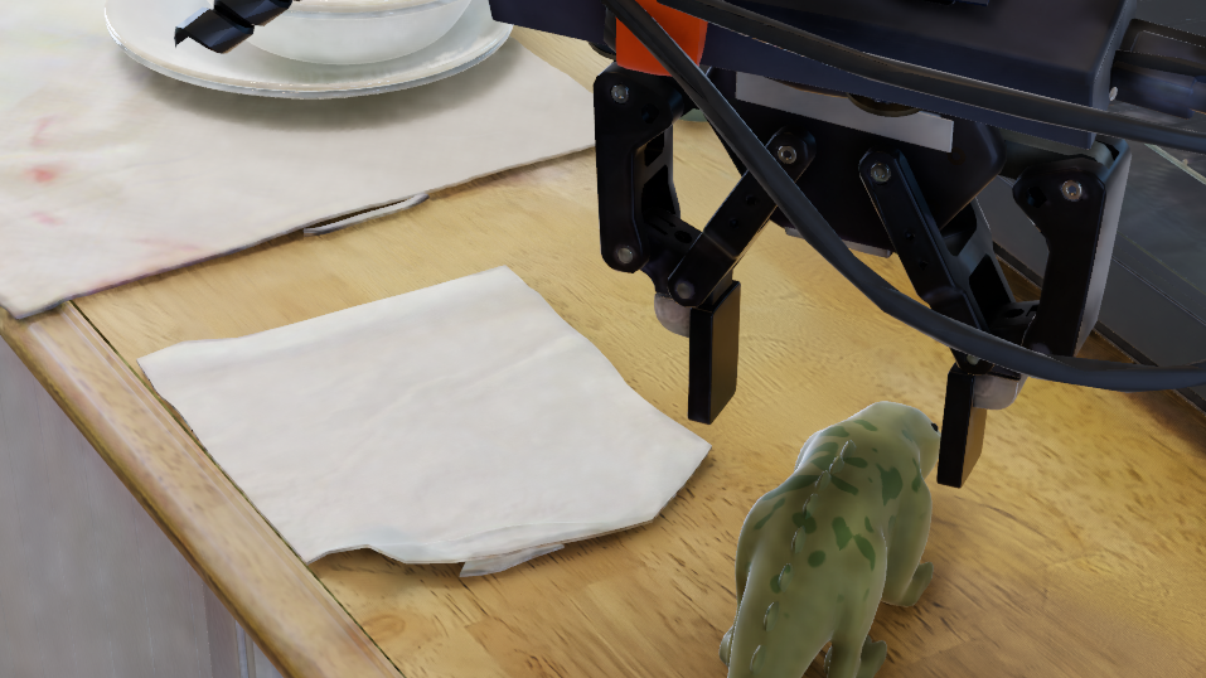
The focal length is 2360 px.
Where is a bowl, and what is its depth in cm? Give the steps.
Location: (382, 34)
Endpoints: (258, 47), (462, 14)
Size in the image = √((462 − 258)² + (47 − 14)²) = 207 px
True size ≈ 8.6 cm
Depth = focal length × true size ÷ size in the image = 2360 × 8.6 ÷ 207 = 98.0 cm
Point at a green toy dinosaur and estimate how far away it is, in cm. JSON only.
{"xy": [842, 556], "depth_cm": 66.0}
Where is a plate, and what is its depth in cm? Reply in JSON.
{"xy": [373, 90], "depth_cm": 95.6}
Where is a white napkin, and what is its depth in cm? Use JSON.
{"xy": [487, 464], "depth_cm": 76.6}
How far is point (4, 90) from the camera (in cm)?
96.8
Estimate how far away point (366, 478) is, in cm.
75.5
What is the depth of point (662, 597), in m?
0.718
